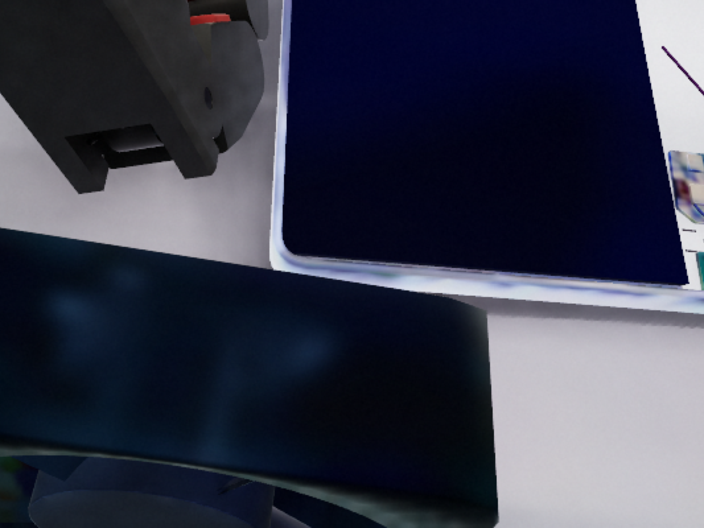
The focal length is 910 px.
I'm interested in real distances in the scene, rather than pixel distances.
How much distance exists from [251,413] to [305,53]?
0.18 meters

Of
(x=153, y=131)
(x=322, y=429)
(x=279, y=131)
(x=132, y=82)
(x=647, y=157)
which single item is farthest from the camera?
(x=647, y=157)

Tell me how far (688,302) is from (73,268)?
207 mm

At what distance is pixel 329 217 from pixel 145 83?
8.2 centimetres

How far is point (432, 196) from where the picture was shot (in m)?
0.29

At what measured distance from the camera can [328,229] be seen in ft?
0.91

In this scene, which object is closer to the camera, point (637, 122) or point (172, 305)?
point (172, 305)

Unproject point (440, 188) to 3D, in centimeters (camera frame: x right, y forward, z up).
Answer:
(2.8, 29.0, 2.4)

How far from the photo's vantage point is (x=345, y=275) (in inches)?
10.84

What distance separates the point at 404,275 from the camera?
0.901 feet

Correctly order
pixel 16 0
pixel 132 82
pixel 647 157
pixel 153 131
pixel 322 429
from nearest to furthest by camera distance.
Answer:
1. pixel 322 429
2. pixel 16 0
3. pixel 132 82
4. pixel 153 131
5. pixel 647 157

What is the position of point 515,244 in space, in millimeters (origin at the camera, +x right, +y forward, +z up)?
(52, 286, 6)

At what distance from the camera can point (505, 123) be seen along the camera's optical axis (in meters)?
0.31

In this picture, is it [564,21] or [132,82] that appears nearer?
[132,82]

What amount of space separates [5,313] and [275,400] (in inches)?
1.90

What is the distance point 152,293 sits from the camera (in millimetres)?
161

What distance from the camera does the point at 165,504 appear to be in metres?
0.17

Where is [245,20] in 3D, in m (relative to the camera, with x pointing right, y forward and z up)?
(-0.035, 0.293, 0.079)

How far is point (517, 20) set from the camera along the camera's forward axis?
32.7 cm

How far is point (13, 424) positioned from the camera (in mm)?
143

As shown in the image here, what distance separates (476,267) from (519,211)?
0.03m

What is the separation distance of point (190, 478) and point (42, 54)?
0.10m

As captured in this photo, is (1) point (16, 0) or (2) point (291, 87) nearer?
(1) point (16, 0)
